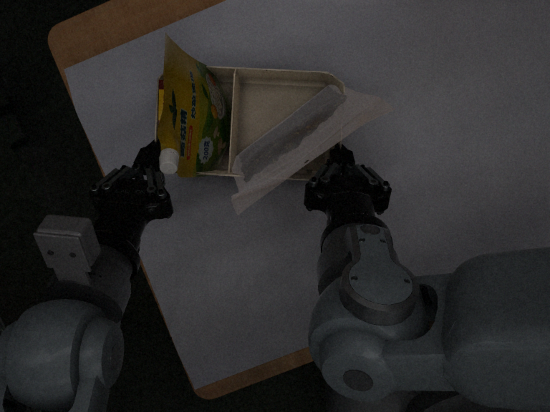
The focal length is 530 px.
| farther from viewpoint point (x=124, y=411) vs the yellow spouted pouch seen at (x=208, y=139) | Point (x=124, y=411). |
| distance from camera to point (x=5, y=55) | 138 cm. |
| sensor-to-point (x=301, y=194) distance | 75 cm. |
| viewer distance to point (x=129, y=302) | 140 cm. |
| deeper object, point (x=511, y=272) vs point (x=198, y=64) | Point (x=198, y=64). |
